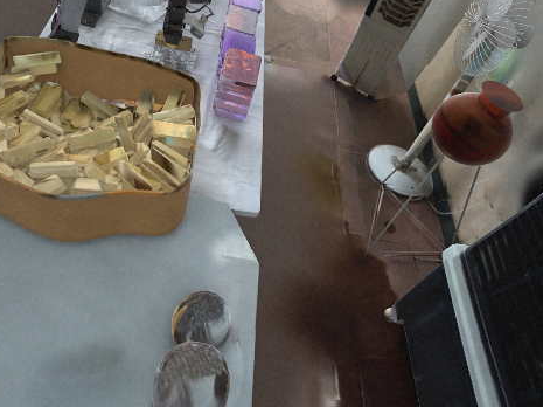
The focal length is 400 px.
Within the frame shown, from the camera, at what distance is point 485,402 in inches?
49.23

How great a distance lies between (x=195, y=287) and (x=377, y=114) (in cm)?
219.7

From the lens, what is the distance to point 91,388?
2.661 ft

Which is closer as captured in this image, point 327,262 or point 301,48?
point 327,262

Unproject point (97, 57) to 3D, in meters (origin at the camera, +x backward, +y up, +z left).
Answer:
(-1.115, 0.406, 0.486)

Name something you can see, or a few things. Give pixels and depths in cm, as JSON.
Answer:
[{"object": "shiny gray ball", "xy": [189, 376], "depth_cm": 75.3}, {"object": "pale wooden block", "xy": [174, 131], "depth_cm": 101.4}]

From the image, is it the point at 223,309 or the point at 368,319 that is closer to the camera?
the point at 223,309

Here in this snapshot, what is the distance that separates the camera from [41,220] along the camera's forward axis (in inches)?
35.52

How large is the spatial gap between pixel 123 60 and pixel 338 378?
4.722ft

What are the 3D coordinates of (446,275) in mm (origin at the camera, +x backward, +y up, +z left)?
(-1523, -269, -656)

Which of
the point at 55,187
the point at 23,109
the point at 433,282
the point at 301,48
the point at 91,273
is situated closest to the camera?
the point at 55,187

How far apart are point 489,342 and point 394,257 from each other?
2.787 ft

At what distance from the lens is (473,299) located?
1.39 meters

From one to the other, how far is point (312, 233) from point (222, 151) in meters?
0.93

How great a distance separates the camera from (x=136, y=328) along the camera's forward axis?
900mm

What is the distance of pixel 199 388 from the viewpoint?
0.75 m

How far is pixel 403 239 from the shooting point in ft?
7.29

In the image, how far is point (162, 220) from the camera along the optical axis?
988mm
